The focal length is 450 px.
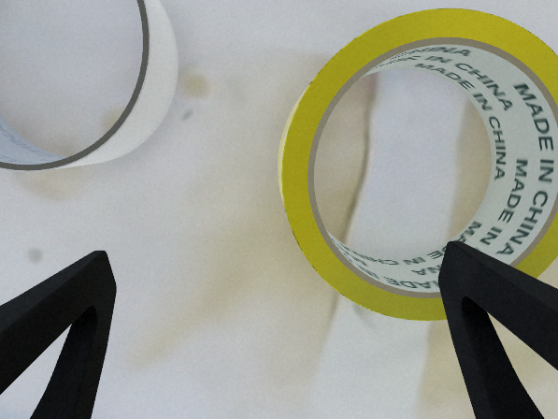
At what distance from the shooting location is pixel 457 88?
0.601 ft

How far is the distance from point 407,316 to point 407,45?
0.084 meters

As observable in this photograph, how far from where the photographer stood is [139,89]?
0.449 ft

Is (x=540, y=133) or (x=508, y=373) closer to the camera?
(x=508, y=373)

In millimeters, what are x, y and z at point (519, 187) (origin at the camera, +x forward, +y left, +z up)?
(165, -85, 8)

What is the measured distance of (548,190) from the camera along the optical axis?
0.149 m

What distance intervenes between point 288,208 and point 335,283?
0.096 ft

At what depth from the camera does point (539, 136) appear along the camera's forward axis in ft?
0.498

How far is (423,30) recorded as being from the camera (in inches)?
5.35

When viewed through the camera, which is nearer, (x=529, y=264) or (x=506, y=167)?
(x=529, y=264)

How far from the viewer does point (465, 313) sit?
0.109m

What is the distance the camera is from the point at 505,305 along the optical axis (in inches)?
3.58

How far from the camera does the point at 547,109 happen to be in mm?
142

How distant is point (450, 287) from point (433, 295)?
34 millimetres

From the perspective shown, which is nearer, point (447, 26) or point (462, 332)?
point (462, 332)

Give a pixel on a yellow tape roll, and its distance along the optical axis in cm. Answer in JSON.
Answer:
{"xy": [539, 161], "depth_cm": 15.4}

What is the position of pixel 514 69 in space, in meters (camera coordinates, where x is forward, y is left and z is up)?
(0.141, -0.070, 0.042)
